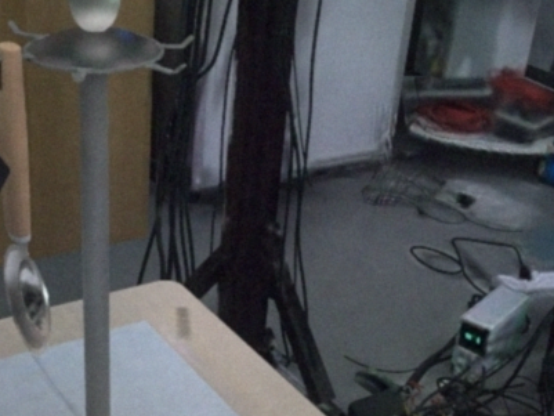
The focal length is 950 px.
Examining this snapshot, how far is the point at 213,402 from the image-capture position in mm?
891

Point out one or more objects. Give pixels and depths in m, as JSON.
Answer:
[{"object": "utensil stand", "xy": [131, 51], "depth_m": 0.553}, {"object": "egg separator", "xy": [17, 209], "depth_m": 0.572}]

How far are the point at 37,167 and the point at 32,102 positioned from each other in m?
0.17

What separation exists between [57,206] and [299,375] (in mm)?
769

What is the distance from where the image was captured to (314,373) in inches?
73.74

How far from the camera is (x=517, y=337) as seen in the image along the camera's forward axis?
2127 mm

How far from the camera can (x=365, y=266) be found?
8.167 ft

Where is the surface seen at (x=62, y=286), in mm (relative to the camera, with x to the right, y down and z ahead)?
(-512, 188, 2269)

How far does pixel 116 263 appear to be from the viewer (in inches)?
94.23

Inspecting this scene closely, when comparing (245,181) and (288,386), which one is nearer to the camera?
(288,386)

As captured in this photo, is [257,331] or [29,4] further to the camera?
[29,4]

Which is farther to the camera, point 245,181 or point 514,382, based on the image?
point 514,382

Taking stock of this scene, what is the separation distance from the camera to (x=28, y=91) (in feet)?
7.17

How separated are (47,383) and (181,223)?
0.83 meters

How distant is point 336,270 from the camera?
8.057 ft

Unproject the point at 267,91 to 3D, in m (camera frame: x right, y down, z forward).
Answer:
(-0.018, -0.213, 1.739)

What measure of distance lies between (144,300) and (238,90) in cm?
76.1

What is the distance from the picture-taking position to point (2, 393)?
34.58 inches
